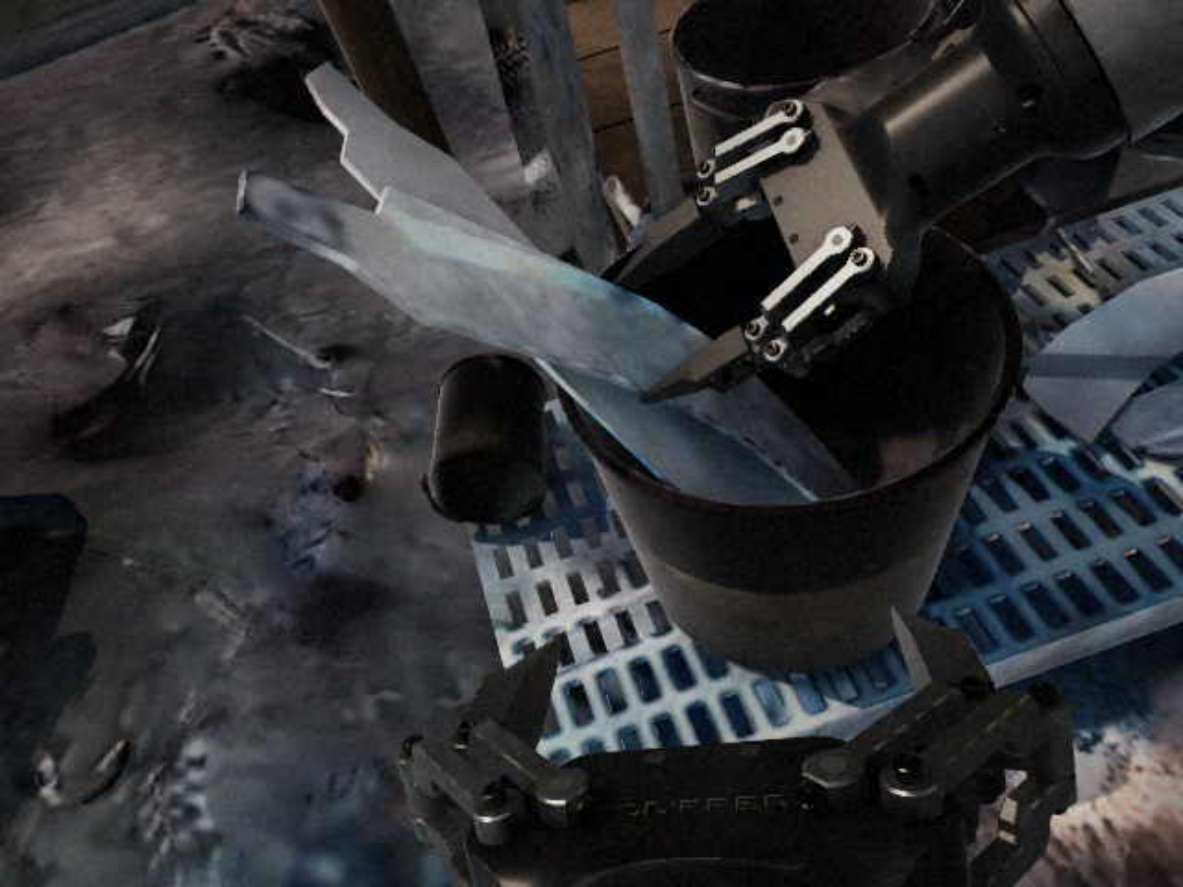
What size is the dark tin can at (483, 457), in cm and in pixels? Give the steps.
Actual size ≈ 11.6 cm
Endpoints: (483, 353), (483, 524)
Apparent size = 524 - 353 = 171 px
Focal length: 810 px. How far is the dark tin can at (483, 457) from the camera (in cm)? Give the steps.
Depth = focal length · actual size / apparent size = 810 · 11.6 / 171 = 54.9 cm
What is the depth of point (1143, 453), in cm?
47.8
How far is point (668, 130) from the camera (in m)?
0.473
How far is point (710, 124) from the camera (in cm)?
62.2
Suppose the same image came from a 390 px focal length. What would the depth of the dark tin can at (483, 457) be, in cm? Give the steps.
Depth = focal length · actual size / apparent size = 390 · 11.6 / 171 = 26.5 cm
